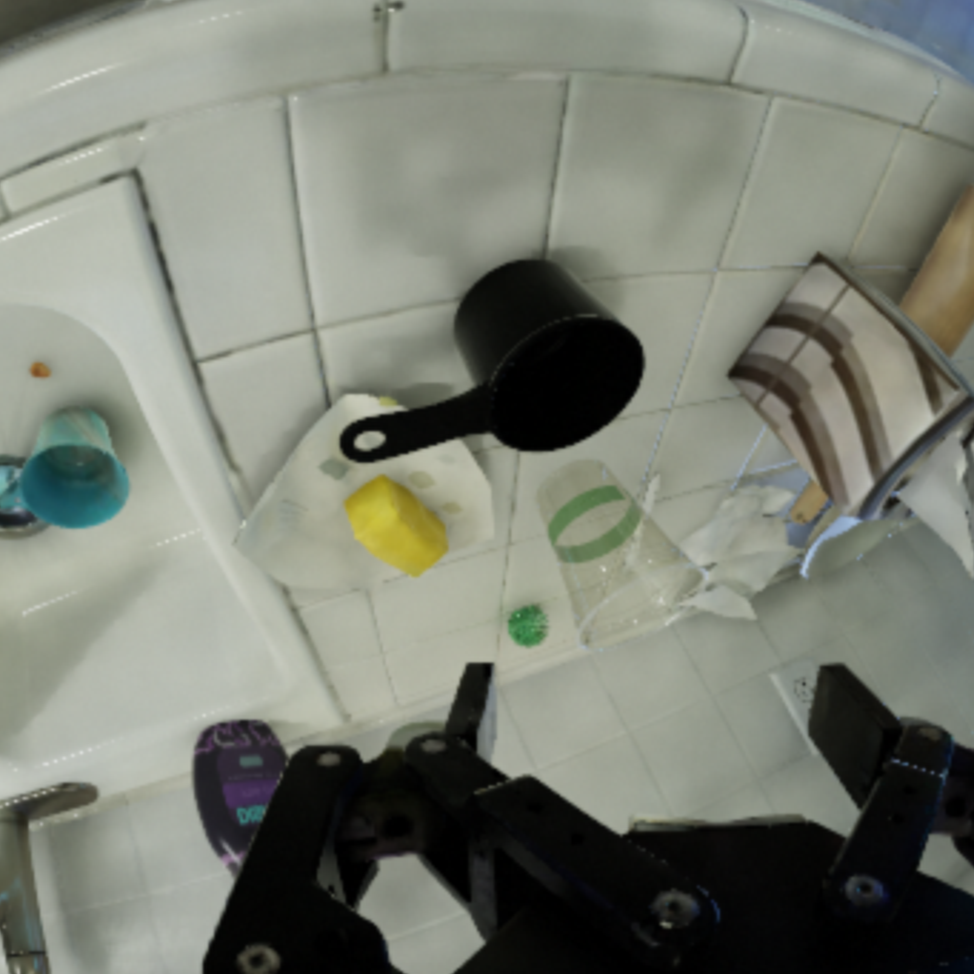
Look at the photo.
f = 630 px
**Question:** how much do i slide the jaws over and up or down so they're lined up on the black measuring cup at (575, 381)
(in cm) A rough figure will do.
**Answer:** Left by 2 centimeters and up by 8 centimeters.

**Question:** Looking at the image, is the striped tissue box at (901, 387) situated on the gripper's left or right?
**Answer:** Right.

**Question:** whats the distance to the clear cup at (624, 544) from the gripper fingers
(in cm) A rough figure will do.
**Answer:** About 21 centimeters.

**Question:** The yellow butter within 52 centimeters of the fingers' ends? Yes or no?
**Answer:** Yes.

**Question:** Is point (935, 235) or point (458, 172) nearer my end effector?
**Answer:** Point (458, 172).

**Question:** Which way should I jog the tool to line it up with point (746, 172), left or right?
**Answer:** Right.

**Question:** Compute the up-down displacement of the striped tissue box at (901, 387) from the gripper's pointing axis in the tool frame. (in cm) A rough figure will do.
**Answer:** Up by 9 centimeters.

